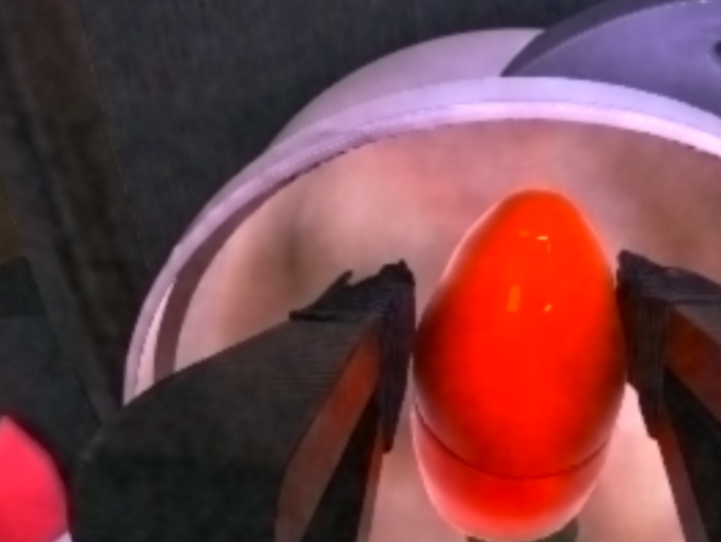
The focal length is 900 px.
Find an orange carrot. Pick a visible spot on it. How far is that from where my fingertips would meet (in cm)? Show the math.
Where the fingertips would meet: at (514, 278), depth ≈ 14.8 cm
Orange carrot: at (521, 507), depth ≈ 13.8 cm
Forward = object depth − fingertip depth = 13.8 − 14.8 = -1.0 cm
Right of the fingertips ≈ 0.1 cm
Down from the fingertips ≈ 3.7 cm
Total distance = √(forward² + right² + down²) = √((-1.0)² + 0.1² + 3.7²) = 3.8 cm
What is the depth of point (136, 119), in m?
0.16
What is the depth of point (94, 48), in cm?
15.6
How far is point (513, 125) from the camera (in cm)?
15.9
